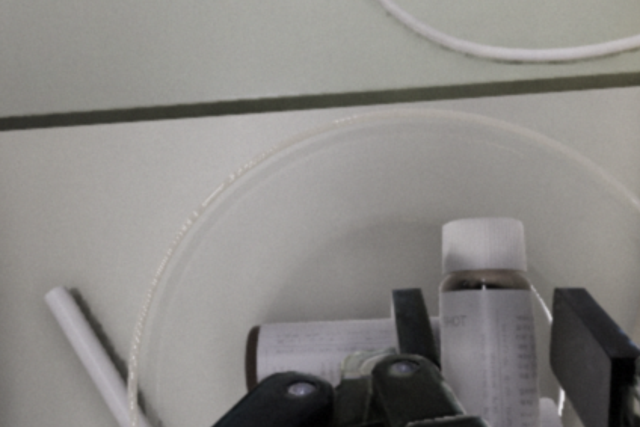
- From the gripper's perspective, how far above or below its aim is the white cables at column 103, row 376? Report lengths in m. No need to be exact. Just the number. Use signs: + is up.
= -0.03
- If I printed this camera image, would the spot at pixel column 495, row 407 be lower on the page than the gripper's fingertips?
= yes
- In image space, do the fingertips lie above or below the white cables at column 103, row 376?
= above
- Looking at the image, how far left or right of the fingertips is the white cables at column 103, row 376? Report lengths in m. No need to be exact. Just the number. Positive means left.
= +0.11
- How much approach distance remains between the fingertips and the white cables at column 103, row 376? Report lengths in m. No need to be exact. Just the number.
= 0.03
